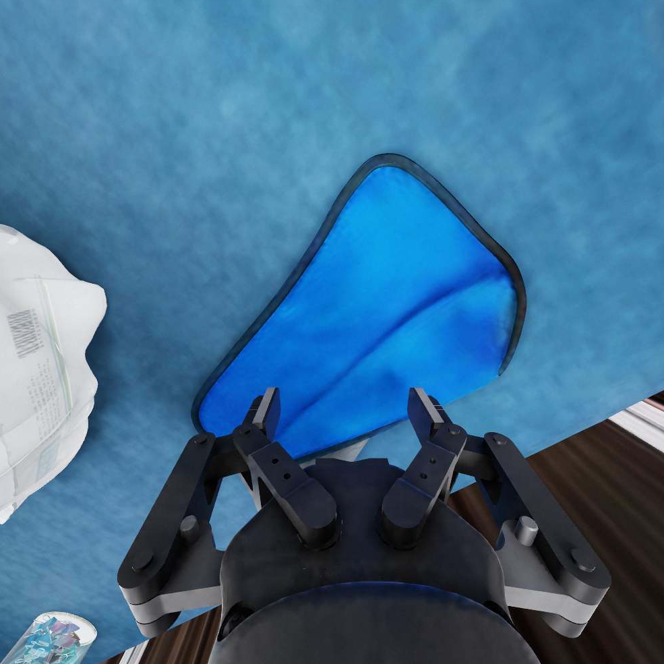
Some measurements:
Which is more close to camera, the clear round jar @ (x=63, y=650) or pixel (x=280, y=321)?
Pixel (x=280, y=321).

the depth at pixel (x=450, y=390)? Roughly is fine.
0.23 m.

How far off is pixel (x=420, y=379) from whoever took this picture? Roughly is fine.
0.22 m.

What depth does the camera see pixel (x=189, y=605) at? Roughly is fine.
0.07 m.

